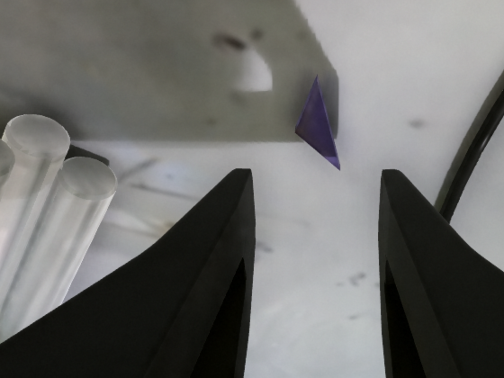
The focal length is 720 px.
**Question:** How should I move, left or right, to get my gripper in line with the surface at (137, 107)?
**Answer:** left

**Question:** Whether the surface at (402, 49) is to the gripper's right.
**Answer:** yes

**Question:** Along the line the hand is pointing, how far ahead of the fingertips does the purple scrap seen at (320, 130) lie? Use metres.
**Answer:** around 0.014 m

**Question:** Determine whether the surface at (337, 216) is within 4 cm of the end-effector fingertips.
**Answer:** yes

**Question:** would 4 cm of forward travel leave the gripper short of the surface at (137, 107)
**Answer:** no

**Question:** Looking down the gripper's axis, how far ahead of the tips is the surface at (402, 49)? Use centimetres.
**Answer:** around 1.7 cm

